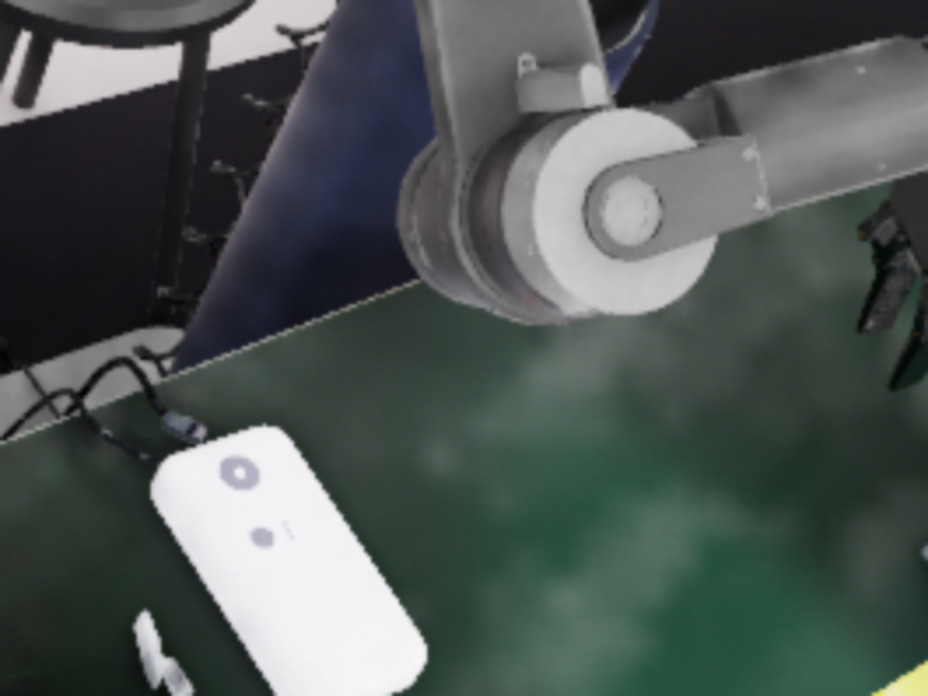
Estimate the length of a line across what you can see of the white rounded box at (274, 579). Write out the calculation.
True span ≈ 7.5 cm
Edges: (224, 612), (351, 531)
Span in pixels = √((351 - 224)² + (612 - 531)²) = 151 px
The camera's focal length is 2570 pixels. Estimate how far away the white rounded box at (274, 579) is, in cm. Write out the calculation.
Distance from the camera = focal length × true span / span in pixels = 2570 × 7.5 / 151 = 127.6 cm
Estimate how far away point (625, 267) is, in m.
0.92
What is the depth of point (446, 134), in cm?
96.3
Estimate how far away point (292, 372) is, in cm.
134.4
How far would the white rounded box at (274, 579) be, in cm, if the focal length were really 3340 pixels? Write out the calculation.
Distance from the camera = focal length × true span / span in pixels = 3340 × 7.5 / 151 = 165.9 cm
